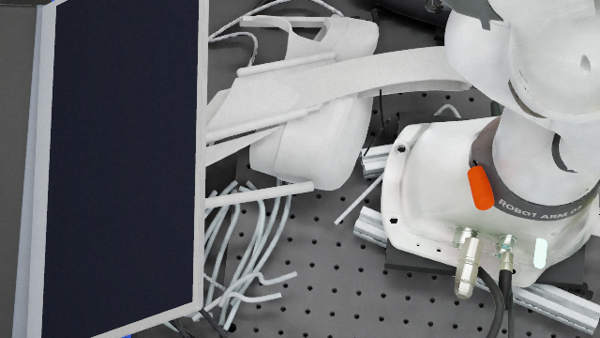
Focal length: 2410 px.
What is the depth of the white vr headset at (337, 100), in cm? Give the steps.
True span ≈ 18.3 cm
Edge pixels: (337, 15), (339, 187)
Apparent span = √((339 - 337)² + (187 - 15)²) = 172 px
Distance from the camera = focal length · true span / apparent span = 2410 · 18.3 / 172 = 256.4 cm
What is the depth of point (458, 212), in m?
2.404
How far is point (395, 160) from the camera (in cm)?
249.4
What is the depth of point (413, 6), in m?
2.583
